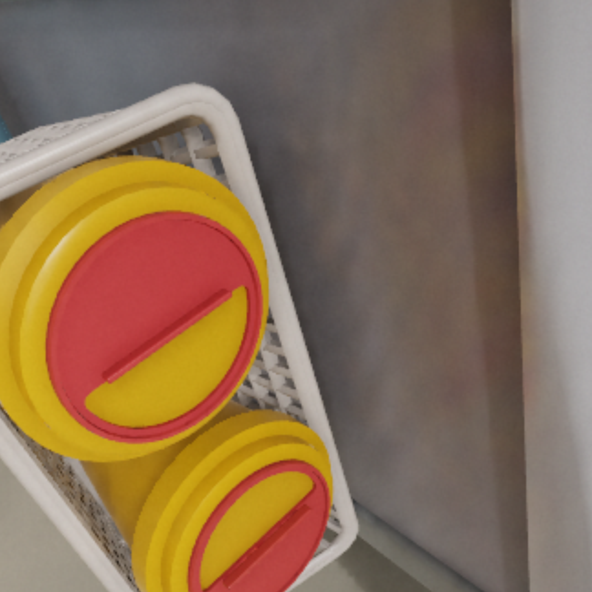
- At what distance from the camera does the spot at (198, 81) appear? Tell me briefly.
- Close to 303 millimetres.
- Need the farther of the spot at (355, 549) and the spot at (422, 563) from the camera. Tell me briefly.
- The spot at (355, 549), I'd say.
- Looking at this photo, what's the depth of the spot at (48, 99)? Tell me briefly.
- Somewhere near 462 millimetres.
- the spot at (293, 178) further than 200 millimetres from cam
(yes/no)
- Yes.
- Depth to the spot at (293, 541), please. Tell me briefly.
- Approximately 335 millimetres.
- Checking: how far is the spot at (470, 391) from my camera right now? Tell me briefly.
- 280 millimetres.
